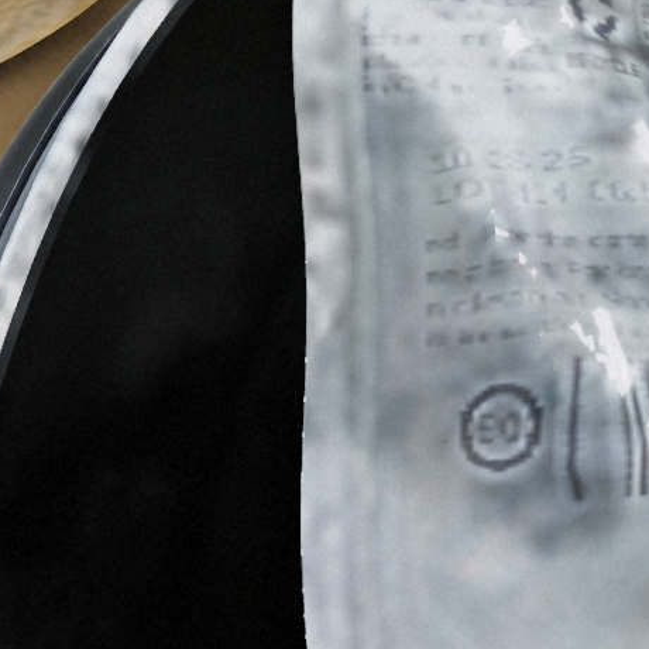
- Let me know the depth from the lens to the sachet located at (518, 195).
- I'd estimate 12.6 cm.
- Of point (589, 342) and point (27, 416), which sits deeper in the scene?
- Point (27, 416) is more distant.
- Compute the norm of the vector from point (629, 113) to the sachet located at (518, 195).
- Roughly 1.3 cm.
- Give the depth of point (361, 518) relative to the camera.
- Estimated at 11.7 cm.
